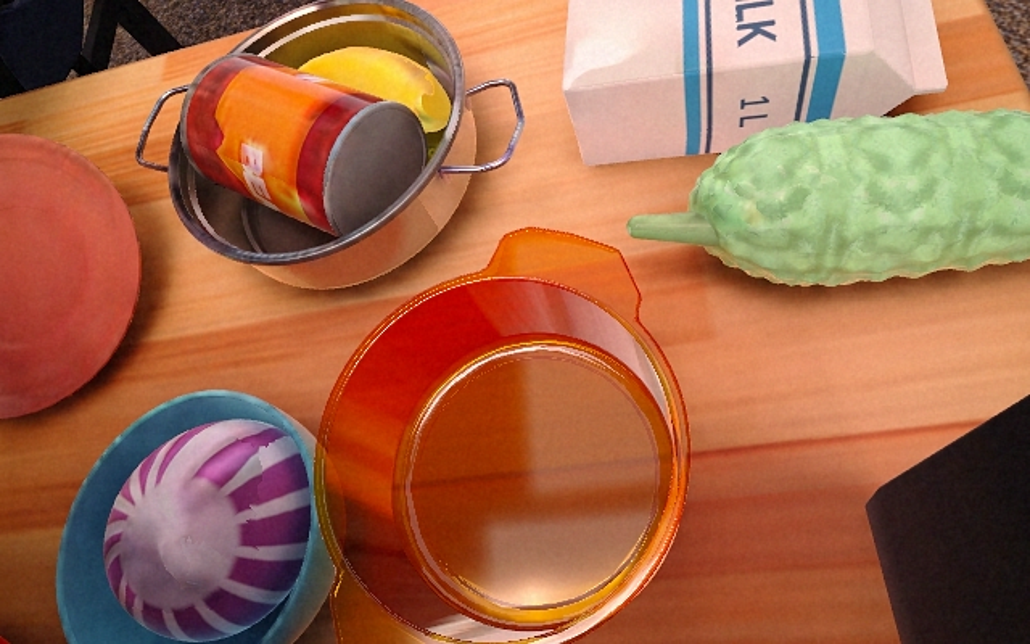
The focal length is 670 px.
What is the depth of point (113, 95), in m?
0.283
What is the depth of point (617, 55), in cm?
17.5
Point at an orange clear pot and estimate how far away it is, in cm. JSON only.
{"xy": [444, 514], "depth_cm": 17.6}
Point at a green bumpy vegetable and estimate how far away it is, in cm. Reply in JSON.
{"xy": [953, 192], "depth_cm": 14.0}
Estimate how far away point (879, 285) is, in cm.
17.2
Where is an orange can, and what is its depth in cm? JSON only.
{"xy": [358, 136], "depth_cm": 18.2}
